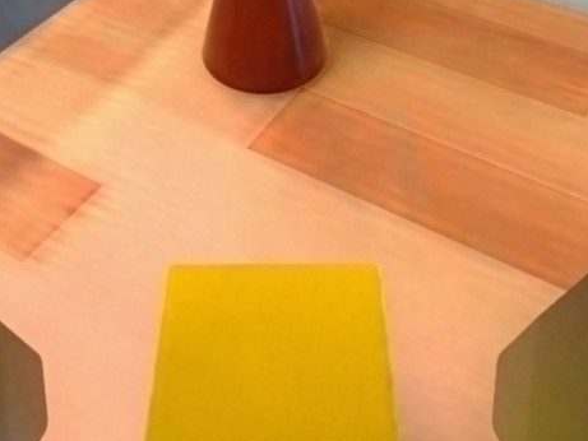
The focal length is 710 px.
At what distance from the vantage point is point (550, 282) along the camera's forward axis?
0.167 meters

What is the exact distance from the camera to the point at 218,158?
19.1 cm

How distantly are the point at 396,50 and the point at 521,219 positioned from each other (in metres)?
0.072

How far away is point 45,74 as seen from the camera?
21.2 cm

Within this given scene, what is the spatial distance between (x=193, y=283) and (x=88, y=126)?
0.119m

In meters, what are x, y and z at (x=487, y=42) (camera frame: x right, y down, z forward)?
(0.061, -0.056, 0.223)

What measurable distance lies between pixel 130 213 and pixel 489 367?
3.63 inches

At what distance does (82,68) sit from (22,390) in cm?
14.0

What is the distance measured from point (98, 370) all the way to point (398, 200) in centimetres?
8.3

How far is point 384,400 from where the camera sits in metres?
0.083

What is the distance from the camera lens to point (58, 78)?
211mm

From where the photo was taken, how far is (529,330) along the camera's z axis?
90 millimetres

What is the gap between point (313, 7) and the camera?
200 mm

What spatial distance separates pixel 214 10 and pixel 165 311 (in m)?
0.129

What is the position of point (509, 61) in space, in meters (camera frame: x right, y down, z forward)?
(0.066, -0.048, 0.217)

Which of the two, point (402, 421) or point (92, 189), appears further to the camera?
point (92, 189)

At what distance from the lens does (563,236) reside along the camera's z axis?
17.5cm

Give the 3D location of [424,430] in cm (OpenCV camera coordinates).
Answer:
(2.6, 4.2, 14.4)

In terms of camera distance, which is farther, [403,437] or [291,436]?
[403,437]

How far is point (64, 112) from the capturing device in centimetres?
20.1

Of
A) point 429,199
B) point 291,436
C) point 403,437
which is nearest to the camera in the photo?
point 291,436

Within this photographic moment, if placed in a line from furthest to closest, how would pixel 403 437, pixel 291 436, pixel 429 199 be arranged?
pixel 429 199 → pixel 403 437 → pixel 291 436
